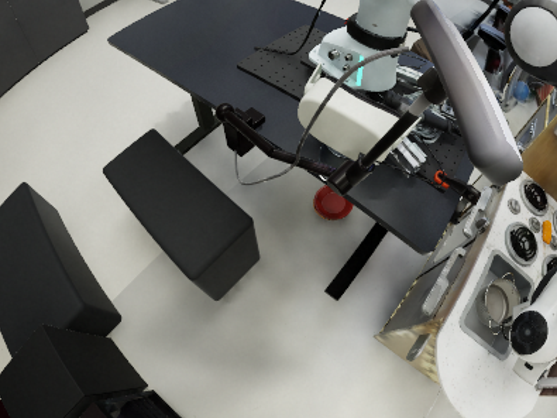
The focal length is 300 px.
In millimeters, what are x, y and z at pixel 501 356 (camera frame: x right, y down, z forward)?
(524, 358, 513)

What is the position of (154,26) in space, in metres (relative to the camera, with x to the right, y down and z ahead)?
(-0.454, -0.645, 0.870)

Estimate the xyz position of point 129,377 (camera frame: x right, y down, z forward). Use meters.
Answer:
(-0.562, 0.620, 0.895)

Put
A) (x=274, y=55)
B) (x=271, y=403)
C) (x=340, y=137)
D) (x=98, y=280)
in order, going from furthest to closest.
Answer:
1. (x=98, y=280)
2. (x=271, y=403)
3. (x=274, y=55)
4. (x=340, y=137)

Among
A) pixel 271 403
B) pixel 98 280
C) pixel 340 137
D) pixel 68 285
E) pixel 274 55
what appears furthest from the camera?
pixel 98 280

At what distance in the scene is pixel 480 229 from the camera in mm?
728

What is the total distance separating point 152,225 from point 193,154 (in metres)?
0.684

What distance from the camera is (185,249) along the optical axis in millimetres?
841

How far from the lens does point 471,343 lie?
1.766 feet

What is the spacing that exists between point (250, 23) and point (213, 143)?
0.748 meters

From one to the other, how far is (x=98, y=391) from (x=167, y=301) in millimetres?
520

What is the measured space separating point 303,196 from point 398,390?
0.937m

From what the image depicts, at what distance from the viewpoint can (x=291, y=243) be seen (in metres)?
1.260

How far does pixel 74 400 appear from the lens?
56.6cm

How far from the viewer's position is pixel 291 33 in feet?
2.611

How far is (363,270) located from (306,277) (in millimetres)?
241

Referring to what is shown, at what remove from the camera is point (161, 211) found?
35.32 inches

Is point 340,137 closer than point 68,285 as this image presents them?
Yes

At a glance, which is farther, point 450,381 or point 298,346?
point 298,346

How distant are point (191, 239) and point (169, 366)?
1.910 feet

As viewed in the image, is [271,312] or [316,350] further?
[271,312]

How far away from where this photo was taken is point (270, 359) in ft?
3.425

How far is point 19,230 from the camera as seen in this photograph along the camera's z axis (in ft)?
3.058
